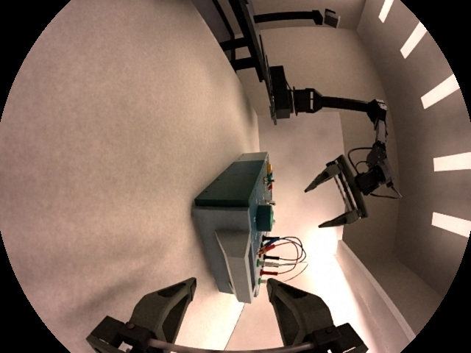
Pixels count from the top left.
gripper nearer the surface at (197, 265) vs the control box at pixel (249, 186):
the surface at (197, 265)
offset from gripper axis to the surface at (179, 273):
left by 68 mm / down by 18 mm
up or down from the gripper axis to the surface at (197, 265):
down
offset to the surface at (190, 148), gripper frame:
left by 59 mm / up by 146 mm / forward by 87 mm
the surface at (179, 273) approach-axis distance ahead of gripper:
38 mm
